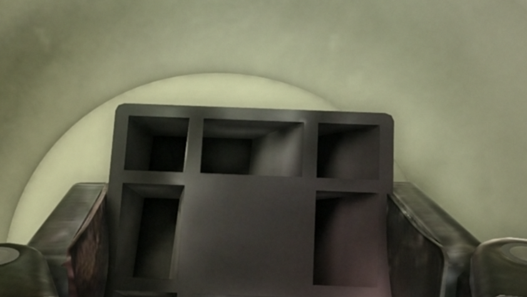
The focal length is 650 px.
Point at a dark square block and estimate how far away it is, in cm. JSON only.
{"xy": [265, 222], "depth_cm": 11.0}
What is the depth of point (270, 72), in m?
0.147
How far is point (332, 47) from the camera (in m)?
0.140
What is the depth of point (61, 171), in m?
0.143
